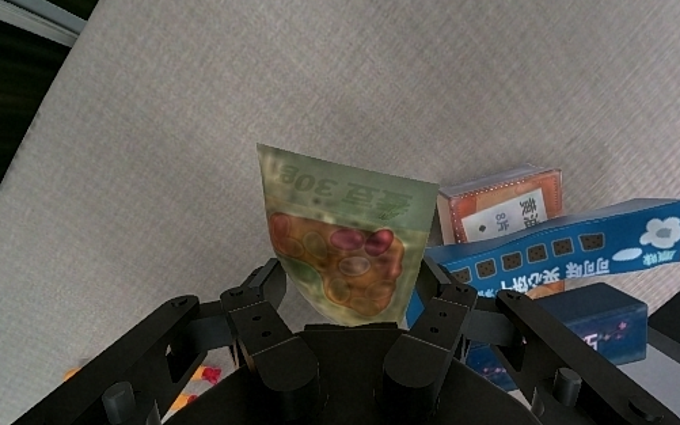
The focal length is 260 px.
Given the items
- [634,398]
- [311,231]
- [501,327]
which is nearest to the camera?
[634,398]

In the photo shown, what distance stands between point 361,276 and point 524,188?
165 millimetres

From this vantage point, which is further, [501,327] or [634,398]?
[501,327]

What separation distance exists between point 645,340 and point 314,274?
0.890 feet

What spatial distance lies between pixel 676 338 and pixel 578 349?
480mm

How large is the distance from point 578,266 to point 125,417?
253 mm

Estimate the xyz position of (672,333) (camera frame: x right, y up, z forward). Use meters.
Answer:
(0.467, -0.171, 0.305)

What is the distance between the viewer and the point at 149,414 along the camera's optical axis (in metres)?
0.063

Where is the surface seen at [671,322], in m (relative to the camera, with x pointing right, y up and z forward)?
(0.475, -0.159, 0.313)

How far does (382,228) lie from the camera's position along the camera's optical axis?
0.123 metres

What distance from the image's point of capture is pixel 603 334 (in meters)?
0.178

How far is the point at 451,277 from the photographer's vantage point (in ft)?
0.397

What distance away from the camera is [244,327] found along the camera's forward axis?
7.4 cm

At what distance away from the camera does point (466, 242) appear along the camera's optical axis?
8.21 inches

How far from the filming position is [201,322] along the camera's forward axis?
9.7 cm

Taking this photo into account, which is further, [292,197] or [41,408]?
[292,197]

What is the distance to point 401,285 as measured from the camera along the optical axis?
0.435 ft
